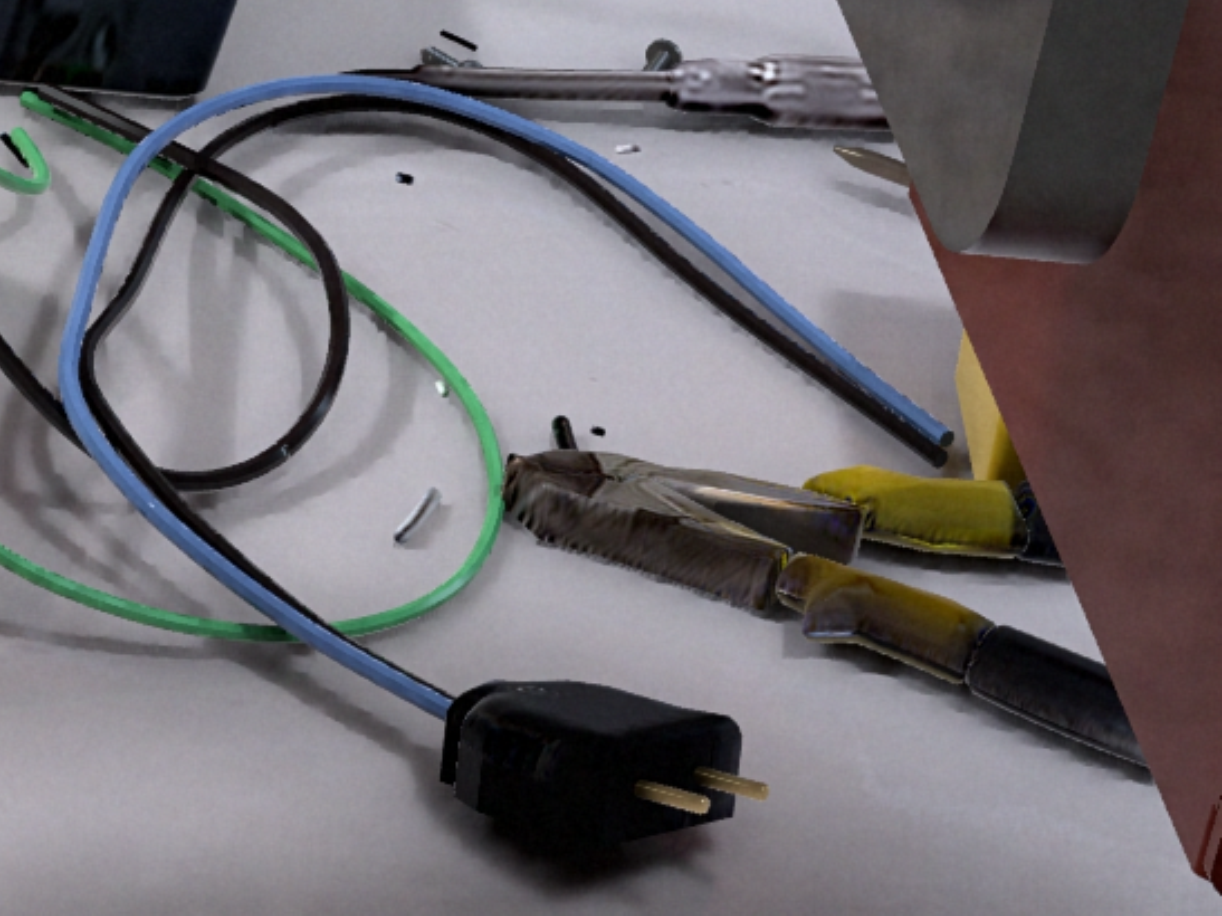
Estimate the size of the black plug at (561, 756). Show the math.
Actual size ≈ 5.0 cm
Edge pixels: (444, 728), (734, 799)
Size in the image = √((734 - 444)² + (799 - 728)²) = 299 px
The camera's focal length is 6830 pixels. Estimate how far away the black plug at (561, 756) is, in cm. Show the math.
Depth = focal length · actual size / size in the image = 6830 · 5.0 / 299 = 114.2 cm
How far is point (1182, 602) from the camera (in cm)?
79.9
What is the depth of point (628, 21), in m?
1.420
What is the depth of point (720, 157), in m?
1.374
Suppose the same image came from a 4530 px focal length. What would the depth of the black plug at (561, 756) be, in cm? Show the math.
Depth = focal length · actual size / size in the image = 4530 · 5.0 / 299 = 75.8 cm
